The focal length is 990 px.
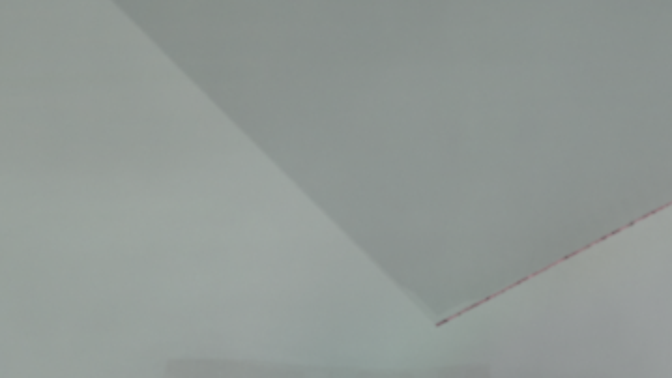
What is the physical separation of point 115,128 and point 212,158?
0.60 inches

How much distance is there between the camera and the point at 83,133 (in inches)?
5.73

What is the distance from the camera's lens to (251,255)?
160 mm

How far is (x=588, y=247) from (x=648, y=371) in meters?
0.033

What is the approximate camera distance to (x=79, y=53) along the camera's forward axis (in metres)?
0.141

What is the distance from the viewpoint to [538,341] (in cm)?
18.2

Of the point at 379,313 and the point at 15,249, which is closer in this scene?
the point at 15,249

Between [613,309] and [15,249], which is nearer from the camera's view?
[15,249]

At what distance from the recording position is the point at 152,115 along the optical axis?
0.147 metres

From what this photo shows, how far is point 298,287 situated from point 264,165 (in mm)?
23

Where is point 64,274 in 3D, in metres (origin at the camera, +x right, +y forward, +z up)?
(-0.042, 0.154, -0.013)

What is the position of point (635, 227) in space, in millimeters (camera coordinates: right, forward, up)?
(54, 177, -7)

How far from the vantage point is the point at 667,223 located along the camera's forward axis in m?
0.178

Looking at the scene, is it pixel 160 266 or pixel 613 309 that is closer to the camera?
pixel 160 266

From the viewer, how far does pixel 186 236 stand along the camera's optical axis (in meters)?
0.156

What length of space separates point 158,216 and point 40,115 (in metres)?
0.024

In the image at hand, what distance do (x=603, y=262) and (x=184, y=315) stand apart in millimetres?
75

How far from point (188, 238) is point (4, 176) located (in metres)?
0.029

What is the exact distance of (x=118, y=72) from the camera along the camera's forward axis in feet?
0.469

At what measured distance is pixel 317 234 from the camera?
16.2 centimetres

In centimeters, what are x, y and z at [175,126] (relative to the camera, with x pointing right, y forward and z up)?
(-2.4, 14.8, 0.9)
